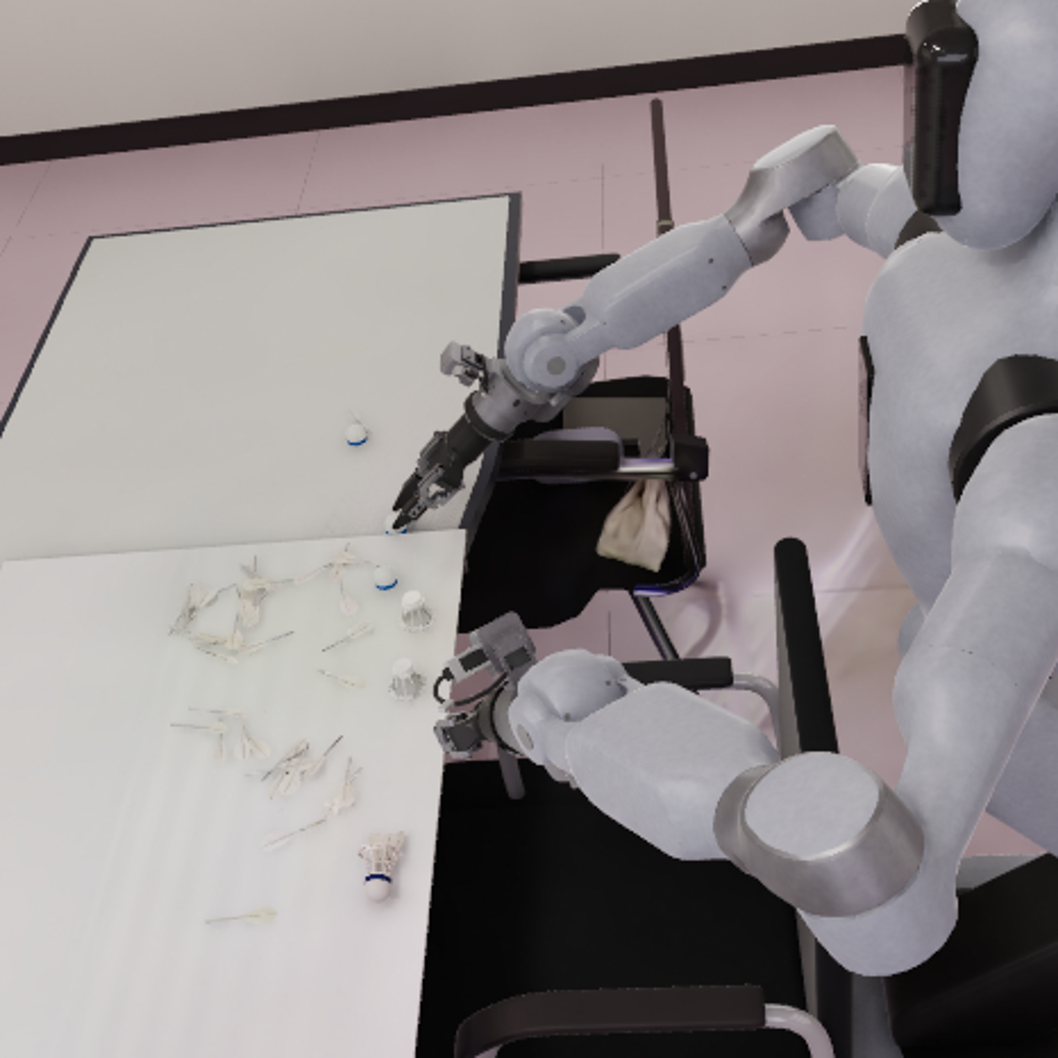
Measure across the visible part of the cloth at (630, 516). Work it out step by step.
Physical size ≈ 8.9 cm
Endpoints: (610, 511), (669, 528)
Apparent size = √((669 − 610)² + (528 − 511)²) = 61 px
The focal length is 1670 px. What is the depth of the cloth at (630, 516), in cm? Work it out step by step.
Distance = focal length × physical size ÷ apparent size = 1670 × 8.9 ÷ 61 = 243.7 cm
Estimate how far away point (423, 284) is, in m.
2.536
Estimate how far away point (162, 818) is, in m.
1.746
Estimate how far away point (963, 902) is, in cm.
188.4
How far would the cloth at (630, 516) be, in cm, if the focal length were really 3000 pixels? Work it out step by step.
Distance = focal length × physical size ÷ apparent size = 3000 × 8.9 ÷ 61 = 437.7 cm
